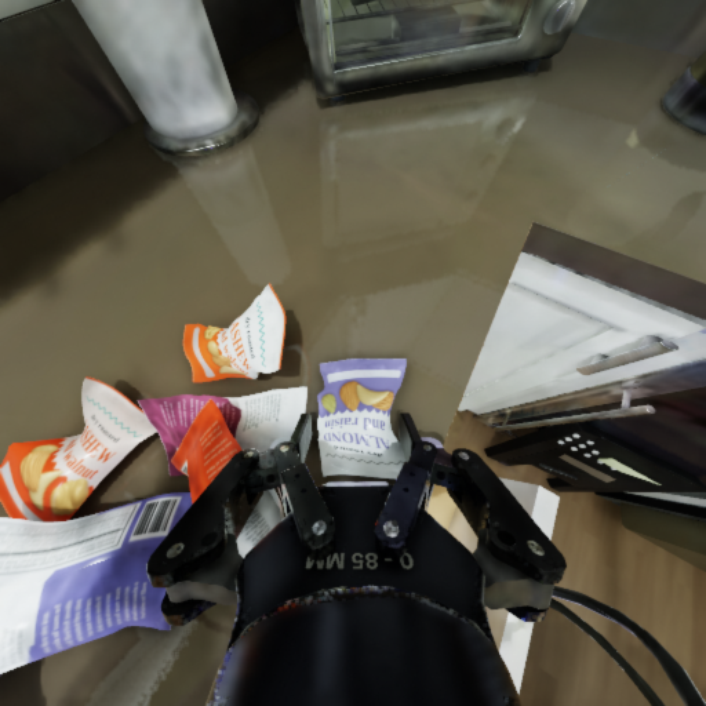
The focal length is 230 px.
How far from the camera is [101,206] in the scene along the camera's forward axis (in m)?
0.29

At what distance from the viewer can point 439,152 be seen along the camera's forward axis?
0.34 meters

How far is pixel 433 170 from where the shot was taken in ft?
1.06

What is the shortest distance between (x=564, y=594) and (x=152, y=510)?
25.6 cm

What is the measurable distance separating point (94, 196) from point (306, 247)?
11.69 inches

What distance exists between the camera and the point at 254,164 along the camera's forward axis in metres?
0.33

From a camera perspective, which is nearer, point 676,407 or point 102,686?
point 102,686

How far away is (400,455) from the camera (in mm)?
166

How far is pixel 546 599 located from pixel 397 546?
0.05m

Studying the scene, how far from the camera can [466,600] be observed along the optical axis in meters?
0.07

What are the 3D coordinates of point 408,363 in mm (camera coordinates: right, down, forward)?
(52, 10, 216)

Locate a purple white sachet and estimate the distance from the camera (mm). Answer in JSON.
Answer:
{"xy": [363, 388], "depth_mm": 184}

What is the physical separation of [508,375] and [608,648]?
1.878 feet

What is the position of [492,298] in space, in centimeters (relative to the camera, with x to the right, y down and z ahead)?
(14.8, -5.8, 24.3)

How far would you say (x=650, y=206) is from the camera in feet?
0.97

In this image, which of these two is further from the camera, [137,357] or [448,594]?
[137,357]

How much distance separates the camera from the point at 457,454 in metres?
0.12

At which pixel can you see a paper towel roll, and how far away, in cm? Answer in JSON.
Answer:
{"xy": [162, 66], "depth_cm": 26.2}

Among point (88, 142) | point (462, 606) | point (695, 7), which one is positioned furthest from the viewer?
point (695, 7)
